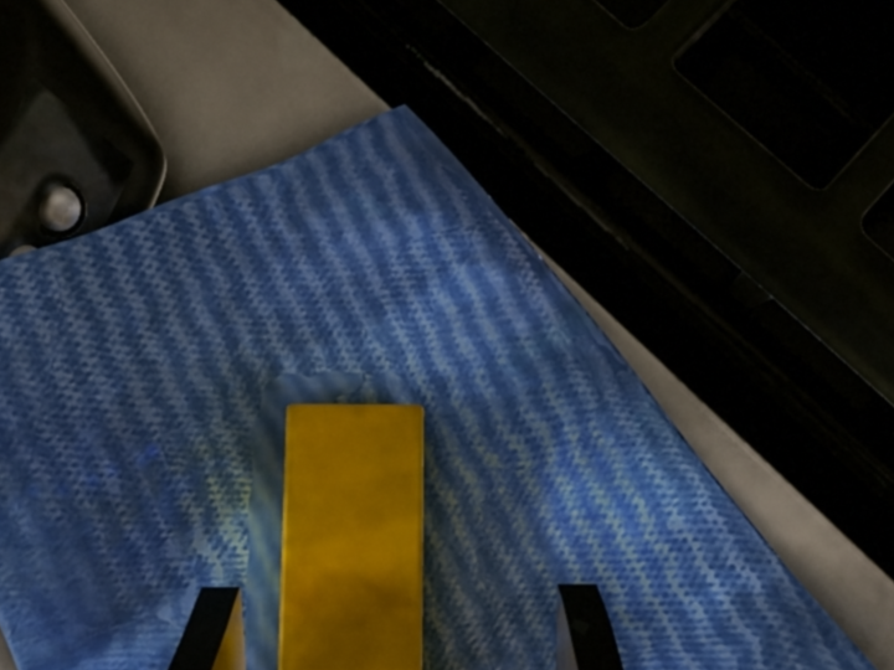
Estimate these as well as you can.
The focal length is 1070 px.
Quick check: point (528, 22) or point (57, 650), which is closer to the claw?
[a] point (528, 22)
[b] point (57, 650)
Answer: b
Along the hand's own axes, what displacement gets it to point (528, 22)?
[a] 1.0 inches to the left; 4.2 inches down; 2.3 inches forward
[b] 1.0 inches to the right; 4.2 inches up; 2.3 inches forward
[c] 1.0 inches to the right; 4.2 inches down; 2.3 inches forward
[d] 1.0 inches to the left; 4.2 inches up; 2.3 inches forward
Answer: b
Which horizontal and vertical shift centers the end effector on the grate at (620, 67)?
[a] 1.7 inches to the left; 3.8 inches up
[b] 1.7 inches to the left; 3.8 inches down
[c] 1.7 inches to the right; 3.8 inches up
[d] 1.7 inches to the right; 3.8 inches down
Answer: c
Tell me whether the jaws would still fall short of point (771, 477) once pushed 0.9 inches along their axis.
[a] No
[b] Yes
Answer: b
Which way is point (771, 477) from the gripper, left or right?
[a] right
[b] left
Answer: a
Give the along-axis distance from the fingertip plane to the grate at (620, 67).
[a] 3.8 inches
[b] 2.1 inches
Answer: b
